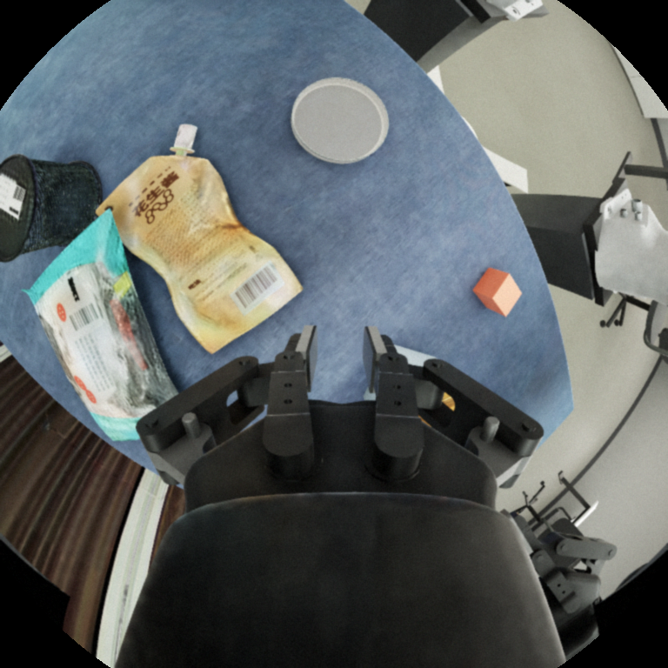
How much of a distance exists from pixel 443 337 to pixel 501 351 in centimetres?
11.1

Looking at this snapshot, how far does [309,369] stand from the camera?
0.417 ft

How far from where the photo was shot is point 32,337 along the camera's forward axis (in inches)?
7.69

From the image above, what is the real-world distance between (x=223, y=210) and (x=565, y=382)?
0.627 m

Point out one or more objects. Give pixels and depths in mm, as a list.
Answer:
- orange cube (492, 286): 261 mm
- black mesh pen holder (82, 172): 144 mm

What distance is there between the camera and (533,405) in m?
0.408

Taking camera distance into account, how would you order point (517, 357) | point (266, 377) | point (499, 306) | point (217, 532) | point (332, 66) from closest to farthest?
point (217, 532) < point (266, 377) < point (332, 66) < point (499, 306) < point (517, 357)

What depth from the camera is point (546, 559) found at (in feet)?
0.324

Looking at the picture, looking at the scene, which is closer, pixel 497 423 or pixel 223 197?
pixel 497 423

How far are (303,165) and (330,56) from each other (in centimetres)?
12.3

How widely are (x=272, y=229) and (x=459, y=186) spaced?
0.634 ft

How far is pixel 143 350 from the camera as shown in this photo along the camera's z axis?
21.6 cm

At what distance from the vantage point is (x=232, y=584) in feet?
0.060

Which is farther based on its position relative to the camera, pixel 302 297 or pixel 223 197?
pixel 302 297

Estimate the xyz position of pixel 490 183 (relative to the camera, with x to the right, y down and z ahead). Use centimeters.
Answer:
(17.4, -16.7, 24.1)

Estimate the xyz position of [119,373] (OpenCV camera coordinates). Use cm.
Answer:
(-19.9, 3.7, 20.2)

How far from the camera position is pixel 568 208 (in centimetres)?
35.1

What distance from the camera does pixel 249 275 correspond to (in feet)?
0.717
